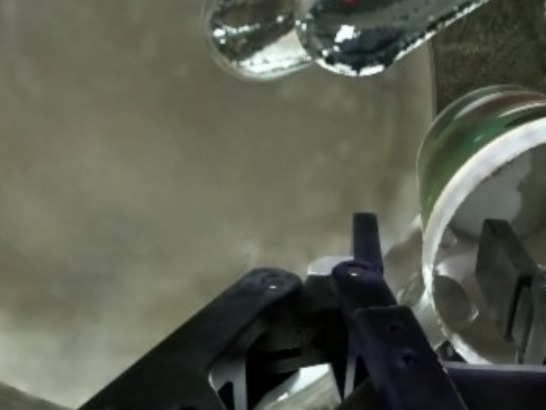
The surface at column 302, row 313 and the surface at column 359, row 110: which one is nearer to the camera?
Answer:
The surface at column 302, row 313
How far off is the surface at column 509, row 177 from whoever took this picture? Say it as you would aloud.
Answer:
Two hundred forty millimetres
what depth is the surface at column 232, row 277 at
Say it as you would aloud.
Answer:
Four hundred twelve millimetres
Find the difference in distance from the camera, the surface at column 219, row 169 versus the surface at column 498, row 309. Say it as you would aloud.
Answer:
Two hundred seventy-two millimetres
